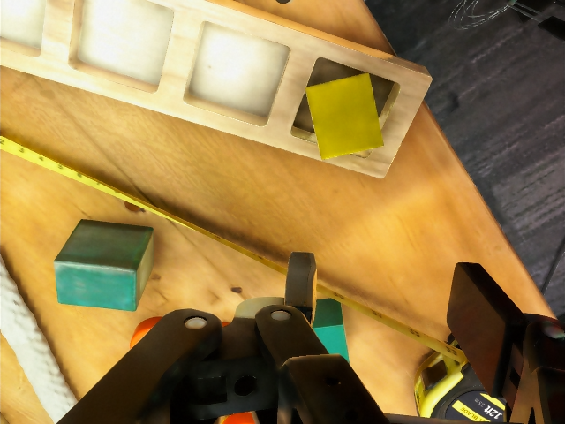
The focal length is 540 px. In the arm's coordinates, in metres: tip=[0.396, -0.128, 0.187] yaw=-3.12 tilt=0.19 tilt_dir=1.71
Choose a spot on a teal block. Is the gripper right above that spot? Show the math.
Teal block: at (127, 250)
Where the gripper would land: (348, 140)
Gap right in the image ~ -0.108 m
Gap up in the image ~ -0.057 m
Image right, in the arm's axes = (cos(yaw), sin(yaw)) = (cos(-3.12), sin(-3.12)) = (-1.000, -0.022)
Image up, in the arm's axes = (-sin(yaw), cos(yaw)) = (0.022, -1.000)
Move = gap right * image right + gap up * image up = -0.108 * (-1.000, -0.022) + (-0.057) * (0.022, -1.000) = (0.107, 0.059) m
Goal = tip + move = (0.396, -0.128) + (0.107, 0.059) = (0.503, -0.069) m
Distance to move = sqrt(0.107**2 + 0.059**2) = 0.122 m
Lined up (within 0.02 m)? 0.122 >= 0.02, so no
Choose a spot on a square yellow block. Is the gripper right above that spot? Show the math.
Square yellow block: at (351, 99)
Where the gripper would land: (348, 140)
Gap right in the image ~ -0.003 m
Gap up in the image ~ 0.027 m
Image right, in the arm's axes = (cos(yaw), sin(yaw)) = (cos(-3.12), sin(-3.12)) = (-1.000, -0.022)
Image up, in the arm's axes = (-sin(yaw), cos(yaw)) = (0.022, -1.000)
Move = gap right * image right + gap up * image up = -0.003 * (-1.000, -0.022) + 0.027 * (0.022, -1.000) = (0.004, -0.027) m
Goal = tip + move = (0.396, -0.128) + (0.004, -0.027) = (0.400, -0.155) m
Distance to move = sqrt(0.004**2 + (-0.027)**2) = 0.027 m
Lined up (within 0.02 m)? 0.027 >= 0.02, so no
